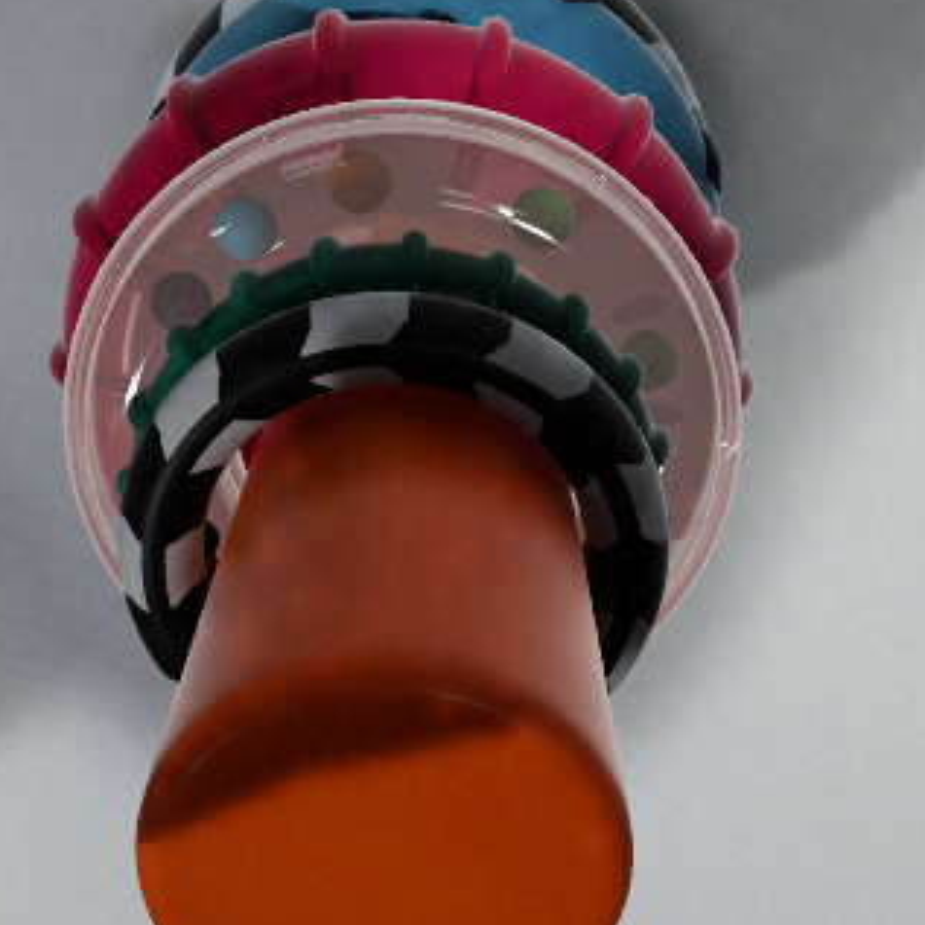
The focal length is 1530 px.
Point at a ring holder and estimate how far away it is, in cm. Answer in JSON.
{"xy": [328, 704], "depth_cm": 11.5}
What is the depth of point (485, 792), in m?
0.118
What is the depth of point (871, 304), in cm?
30.4
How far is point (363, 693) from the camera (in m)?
0.114
